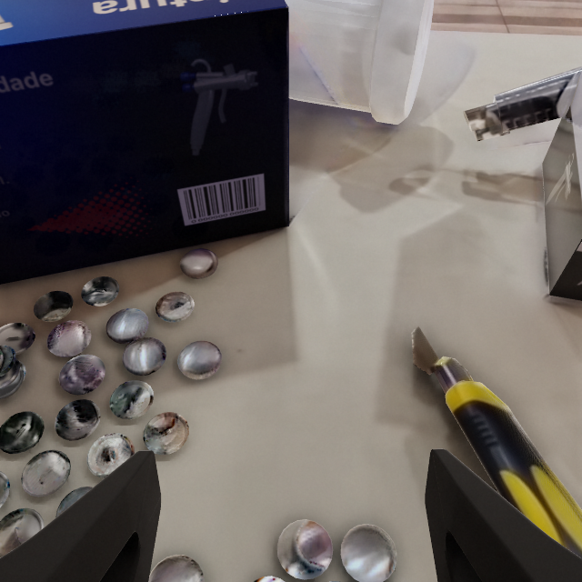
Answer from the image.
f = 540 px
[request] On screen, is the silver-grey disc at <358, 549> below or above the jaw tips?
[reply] Below.
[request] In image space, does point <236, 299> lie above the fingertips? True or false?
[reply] True.
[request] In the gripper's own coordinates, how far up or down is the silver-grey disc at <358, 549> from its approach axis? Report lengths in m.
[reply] Down by 0.102 m.
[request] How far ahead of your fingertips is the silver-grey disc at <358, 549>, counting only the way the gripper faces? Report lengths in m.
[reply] 0.064 m.
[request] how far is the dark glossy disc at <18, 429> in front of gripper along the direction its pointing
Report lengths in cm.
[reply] 11.1 cm.
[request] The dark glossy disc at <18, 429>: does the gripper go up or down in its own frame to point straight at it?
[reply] Down.
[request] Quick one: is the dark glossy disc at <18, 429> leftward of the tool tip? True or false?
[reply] True.
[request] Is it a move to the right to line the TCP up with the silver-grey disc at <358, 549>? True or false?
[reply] True.
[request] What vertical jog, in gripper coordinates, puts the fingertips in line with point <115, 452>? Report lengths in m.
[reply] Down by 0.089 m.
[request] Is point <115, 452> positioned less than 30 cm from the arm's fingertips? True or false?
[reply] True.
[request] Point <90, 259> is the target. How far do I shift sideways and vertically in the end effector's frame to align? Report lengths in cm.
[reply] Left by 11.5 cm and down by 3.7 cm.
